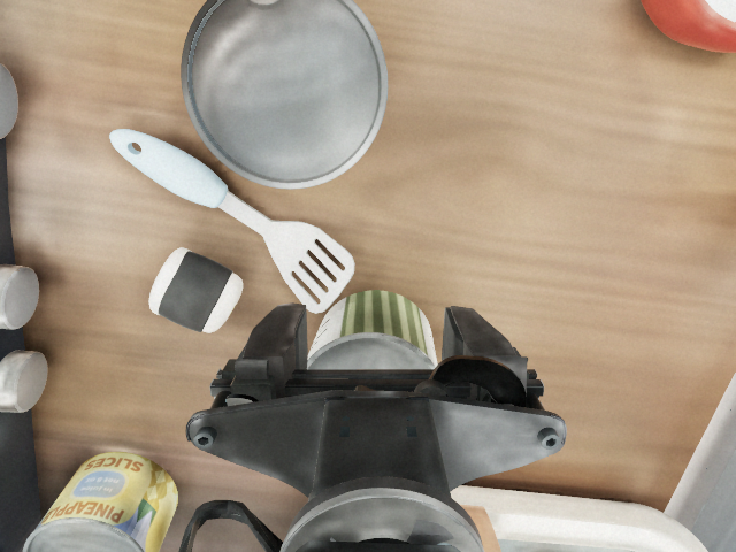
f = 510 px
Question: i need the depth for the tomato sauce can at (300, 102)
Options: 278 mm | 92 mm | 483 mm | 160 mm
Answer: 160 mm

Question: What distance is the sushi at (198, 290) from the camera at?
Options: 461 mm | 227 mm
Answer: 227 mm

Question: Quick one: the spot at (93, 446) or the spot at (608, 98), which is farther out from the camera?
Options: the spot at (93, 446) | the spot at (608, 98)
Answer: the spot at (93, 446)

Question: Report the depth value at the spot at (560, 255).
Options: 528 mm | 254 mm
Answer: 254 mm

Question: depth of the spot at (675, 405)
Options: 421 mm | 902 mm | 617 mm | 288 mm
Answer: 288 mm

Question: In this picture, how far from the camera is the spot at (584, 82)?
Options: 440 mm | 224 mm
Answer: 224 mm

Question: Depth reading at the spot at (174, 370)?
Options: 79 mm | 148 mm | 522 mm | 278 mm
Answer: 278 mm

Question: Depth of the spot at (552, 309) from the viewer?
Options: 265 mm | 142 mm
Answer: 265 mm

